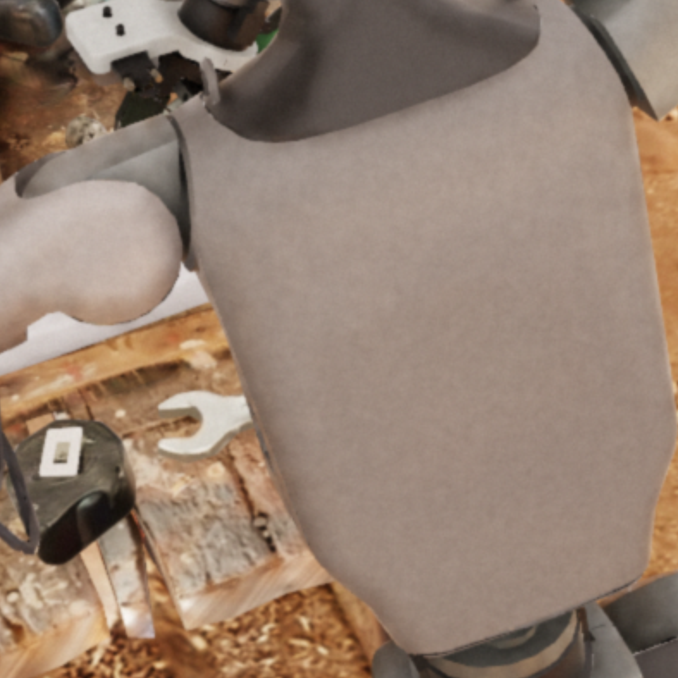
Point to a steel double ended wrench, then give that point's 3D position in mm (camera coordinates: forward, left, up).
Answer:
(214, 437), at (1184, 73, -58)

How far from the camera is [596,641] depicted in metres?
1.09

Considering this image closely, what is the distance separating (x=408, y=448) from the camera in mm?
933

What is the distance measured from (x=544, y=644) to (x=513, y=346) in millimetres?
189

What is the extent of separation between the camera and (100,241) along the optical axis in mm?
888

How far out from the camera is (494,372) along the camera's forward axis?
0.93 meters

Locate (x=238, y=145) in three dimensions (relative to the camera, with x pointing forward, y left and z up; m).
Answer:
(0.875, 0.044, 0.084)

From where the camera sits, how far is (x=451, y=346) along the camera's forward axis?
915 mm

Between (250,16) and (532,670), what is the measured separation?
16.85 inches

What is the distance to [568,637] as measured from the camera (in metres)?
1.05

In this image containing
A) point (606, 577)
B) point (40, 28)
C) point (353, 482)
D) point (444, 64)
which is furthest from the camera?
point (40, 28)

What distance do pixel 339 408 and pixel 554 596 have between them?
0.527ft

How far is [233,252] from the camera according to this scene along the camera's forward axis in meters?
0.88

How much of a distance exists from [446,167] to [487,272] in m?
0.05

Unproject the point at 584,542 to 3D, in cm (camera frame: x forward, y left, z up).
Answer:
(98.5, -11.7, -9.8)

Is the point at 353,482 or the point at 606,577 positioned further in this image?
the point at 606,577

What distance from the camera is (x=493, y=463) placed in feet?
3.12

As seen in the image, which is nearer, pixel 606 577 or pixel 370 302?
pixel 370 302
